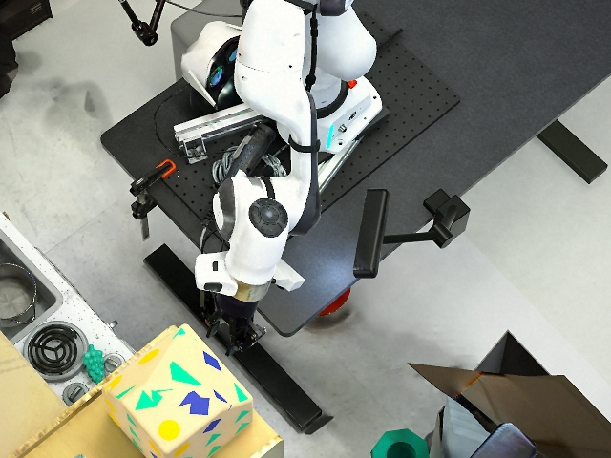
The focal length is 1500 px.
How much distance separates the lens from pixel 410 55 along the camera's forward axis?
3223mm

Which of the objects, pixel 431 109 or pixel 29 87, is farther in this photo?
pixel 29 87

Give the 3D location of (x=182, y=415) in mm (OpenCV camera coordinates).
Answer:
(-192, 293, 2351)

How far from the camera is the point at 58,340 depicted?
3.065m

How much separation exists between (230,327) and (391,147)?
67.9cm

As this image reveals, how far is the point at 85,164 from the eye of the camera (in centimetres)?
390.8

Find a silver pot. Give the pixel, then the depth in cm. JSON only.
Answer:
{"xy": [7, 297], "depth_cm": 318.3}

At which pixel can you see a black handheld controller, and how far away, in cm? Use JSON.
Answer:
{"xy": [250, 156], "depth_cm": 304.3}

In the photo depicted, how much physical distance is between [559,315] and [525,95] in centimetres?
75.6

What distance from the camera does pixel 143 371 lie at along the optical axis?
2.409 meters

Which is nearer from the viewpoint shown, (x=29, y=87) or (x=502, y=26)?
(x=502, y=26)

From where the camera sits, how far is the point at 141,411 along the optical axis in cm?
235.2

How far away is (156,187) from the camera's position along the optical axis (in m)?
3.079

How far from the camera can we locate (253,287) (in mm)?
2511

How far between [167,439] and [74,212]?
1.602m

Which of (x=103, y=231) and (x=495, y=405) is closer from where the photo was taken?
(x=495, y=405)

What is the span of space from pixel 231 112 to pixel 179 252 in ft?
2.538

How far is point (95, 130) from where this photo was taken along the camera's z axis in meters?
3.955

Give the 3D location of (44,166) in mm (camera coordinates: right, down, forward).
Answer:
(-680, -163, 3903)
